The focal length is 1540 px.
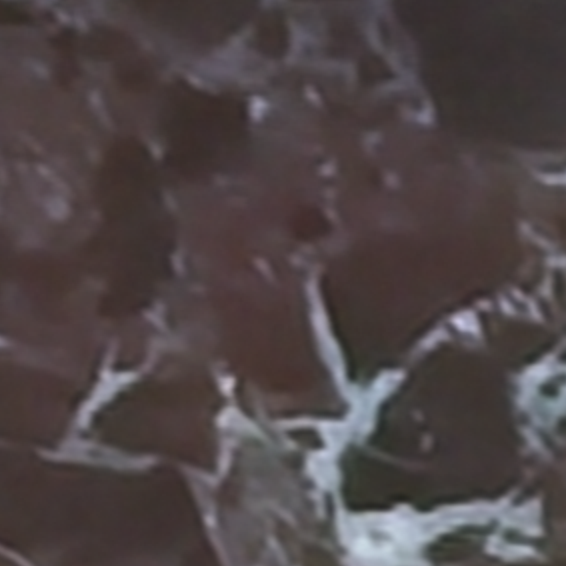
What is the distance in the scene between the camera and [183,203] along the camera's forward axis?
39.1 cm

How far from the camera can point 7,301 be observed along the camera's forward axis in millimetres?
392

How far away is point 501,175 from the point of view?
0.384 meters

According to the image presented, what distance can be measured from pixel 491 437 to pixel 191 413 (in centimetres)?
7.5

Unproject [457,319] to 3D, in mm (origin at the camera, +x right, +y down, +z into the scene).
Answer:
(43, 9, 382)

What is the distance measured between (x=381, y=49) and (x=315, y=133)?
0.027 m

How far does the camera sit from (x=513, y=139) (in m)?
0.385

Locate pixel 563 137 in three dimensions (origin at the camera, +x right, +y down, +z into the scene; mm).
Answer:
(71, -37, 384)

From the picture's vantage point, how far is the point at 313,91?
39.0cm

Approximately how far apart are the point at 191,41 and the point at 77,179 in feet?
0.149

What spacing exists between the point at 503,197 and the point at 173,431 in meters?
0.101

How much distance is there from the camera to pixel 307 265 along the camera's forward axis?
0.387 metres

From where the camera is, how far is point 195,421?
0.386m

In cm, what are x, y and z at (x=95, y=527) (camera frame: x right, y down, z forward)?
(-4.6, 6.0, 38.5)

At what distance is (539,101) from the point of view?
385mm

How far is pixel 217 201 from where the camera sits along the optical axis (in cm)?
39.0
